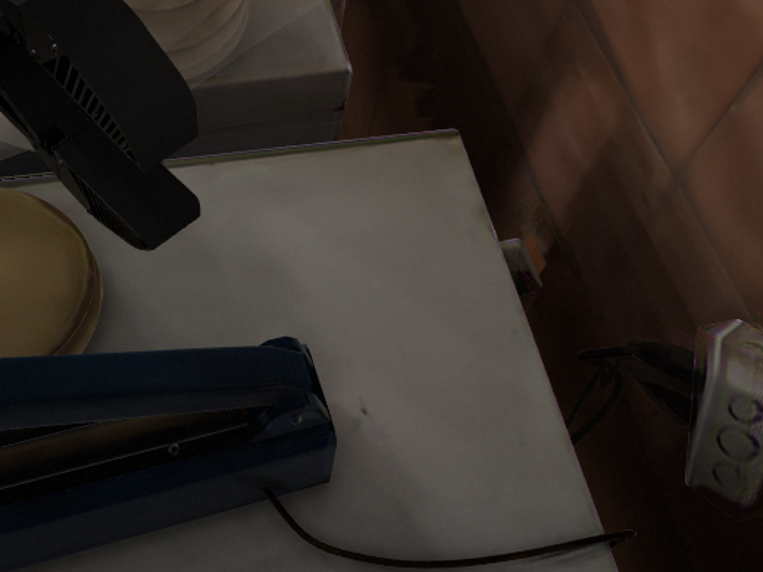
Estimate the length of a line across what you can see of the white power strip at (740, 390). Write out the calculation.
Real span ~ 12.7 cm
Edge pixels: (728, 514), (748, 323)
Span in the image = sqrt((748 - 728)**2 + (514 - 323)**2) = 192 px
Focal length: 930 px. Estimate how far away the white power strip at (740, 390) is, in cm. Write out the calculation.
Depth = focal length * real span / span in the image = 930 * 12.7 / 192 = 61.5 cm
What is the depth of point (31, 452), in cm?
48.2
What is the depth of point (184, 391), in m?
0.44
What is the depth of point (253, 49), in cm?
76.0
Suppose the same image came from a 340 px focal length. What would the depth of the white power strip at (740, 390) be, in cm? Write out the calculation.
Depth = focal length * real span / span in the image = 340 * 12.7 / 192 = 22.5 cm
